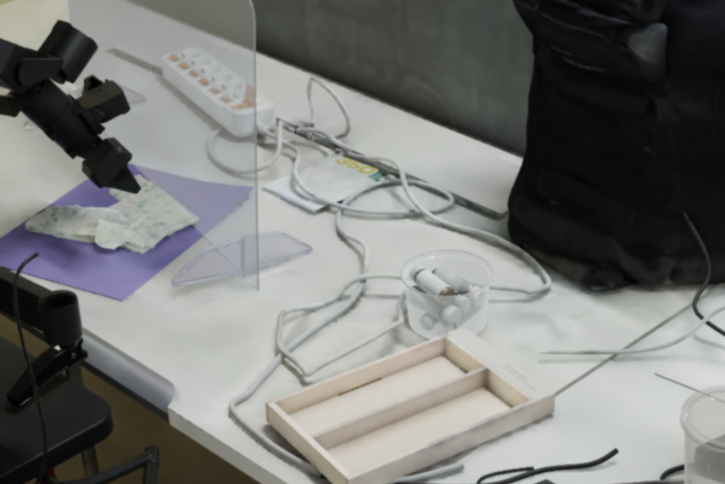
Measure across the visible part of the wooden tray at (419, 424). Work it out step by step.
True span: about 28.5 cm
Edges: (300, 452), (521, 368)
Span in the image = sqrt((521 - 300)^2 + (452 - 368)^2) = 236 px
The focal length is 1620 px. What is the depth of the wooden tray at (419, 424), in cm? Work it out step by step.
Distance = focal length * true span / span in the image = 1620 * 28.5 / 236 = 195.6 cm
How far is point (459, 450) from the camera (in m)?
1.808
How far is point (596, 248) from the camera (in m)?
2.119
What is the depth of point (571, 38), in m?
2.028
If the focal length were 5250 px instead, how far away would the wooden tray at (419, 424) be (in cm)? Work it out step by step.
Distance = focal length * true span / span in the image = 5250 * 28.5 / 236 = 634.0 cm
